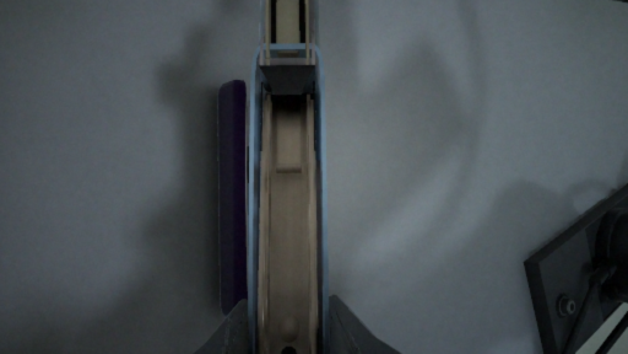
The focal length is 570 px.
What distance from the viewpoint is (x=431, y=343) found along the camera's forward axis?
1.016ft

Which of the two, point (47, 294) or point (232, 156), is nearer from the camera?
point (47, 294)

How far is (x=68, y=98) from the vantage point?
0.652ft

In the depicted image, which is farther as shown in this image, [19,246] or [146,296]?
[146,296]

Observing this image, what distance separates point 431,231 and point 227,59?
0.149 metres

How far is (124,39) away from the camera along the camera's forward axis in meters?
0.212

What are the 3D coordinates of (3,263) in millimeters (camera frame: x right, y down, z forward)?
(-101, 28, 184)

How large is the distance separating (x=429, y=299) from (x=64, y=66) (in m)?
0.216

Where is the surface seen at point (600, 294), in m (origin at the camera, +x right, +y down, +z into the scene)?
(0.206, 0.084, 0.408)

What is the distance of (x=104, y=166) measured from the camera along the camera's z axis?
0.206 m

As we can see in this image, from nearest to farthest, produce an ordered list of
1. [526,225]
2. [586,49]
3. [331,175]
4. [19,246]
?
[19,246], [331,175], [526,225], [586,49]

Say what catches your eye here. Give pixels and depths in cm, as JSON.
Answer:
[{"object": "light blue stapler", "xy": [298, 184], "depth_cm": 14.4}]

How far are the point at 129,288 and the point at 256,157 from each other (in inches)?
3.73

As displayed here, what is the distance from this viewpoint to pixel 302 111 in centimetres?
15.1

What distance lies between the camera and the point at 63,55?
0.651 ft

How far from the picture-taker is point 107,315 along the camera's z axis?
20.4 centimetres

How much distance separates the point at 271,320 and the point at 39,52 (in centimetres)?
12.8

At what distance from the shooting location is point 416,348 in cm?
30.2
